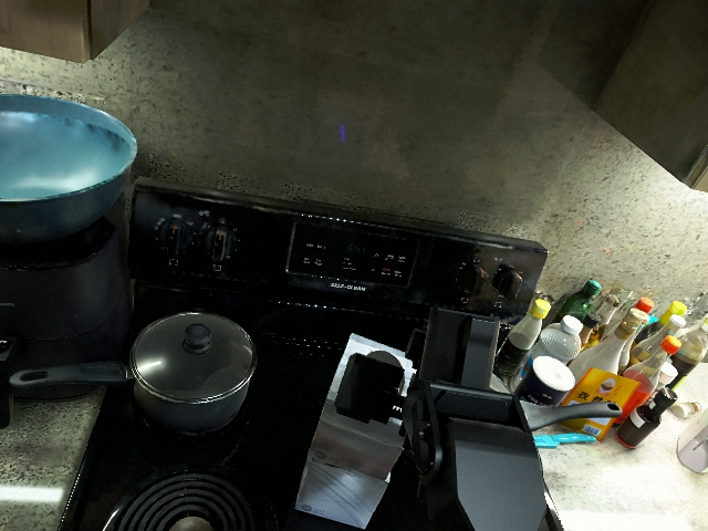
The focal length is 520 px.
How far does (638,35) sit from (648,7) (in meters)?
0.04

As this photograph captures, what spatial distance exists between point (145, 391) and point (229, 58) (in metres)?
0.54

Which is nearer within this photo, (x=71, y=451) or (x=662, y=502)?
(x=71, y=451)

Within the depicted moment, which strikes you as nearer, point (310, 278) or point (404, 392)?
point (404, 392)

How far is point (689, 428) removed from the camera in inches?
44.03

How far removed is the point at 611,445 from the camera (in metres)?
1.10

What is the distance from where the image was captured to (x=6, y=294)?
0.72m

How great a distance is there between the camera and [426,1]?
80.1 cm

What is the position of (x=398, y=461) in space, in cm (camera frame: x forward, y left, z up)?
(88.1, -7.6, -33.5)

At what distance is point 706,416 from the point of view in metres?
1.08

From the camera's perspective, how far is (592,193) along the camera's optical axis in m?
1.05

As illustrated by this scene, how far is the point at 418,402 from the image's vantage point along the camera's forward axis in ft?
1.21

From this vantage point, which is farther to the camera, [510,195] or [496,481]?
[510,195]

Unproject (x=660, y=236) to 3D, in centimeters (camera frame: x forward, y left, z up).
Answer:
(113.2, -67.3, 6.4)

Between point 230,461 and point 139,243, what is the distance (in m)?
0.38

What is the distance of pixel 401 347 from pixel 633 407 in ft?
1.67

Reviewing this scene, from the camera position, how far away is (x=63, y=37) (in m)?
0.52
